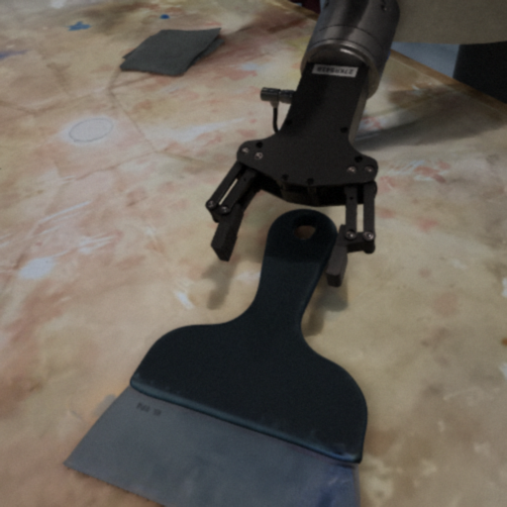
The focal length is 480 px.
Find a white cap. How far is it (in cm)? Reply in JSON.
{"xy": [88, 127], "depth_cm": 55.1}
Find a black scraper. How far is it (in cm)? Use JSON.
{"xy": [251, 387], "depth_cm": 28.6}
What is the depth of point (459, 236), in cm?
37.3
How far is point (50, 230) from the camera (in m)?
0.42
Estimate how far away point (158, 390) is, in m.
0.29
